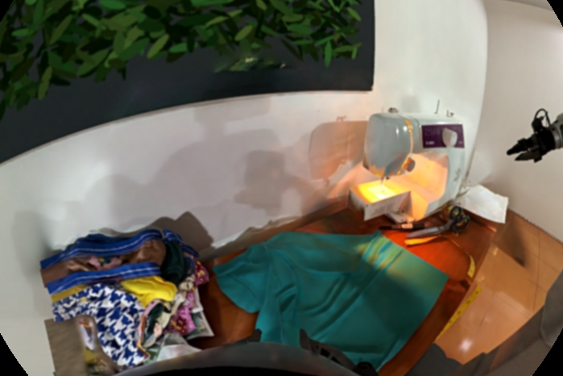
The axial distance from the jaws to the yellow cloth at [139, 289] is 12.1 cm.
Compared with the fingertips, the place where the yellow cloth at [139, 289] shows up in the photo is higher.
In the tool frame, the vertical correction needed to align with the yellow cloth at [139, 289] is 3.4 cm down.
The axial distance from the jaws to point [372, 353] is 15.3 cm.
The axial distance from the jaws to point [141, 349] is 9.1 cm.
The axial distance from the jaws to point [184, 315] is 17.7 cm.
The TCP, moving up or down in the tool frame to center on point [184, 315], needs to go 9.5 cm down.
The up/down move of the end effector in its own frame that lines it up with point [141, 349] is 12.5 cm down.
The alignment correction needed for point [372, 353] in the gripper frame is 15.5 cm right and 15.8 cm down.
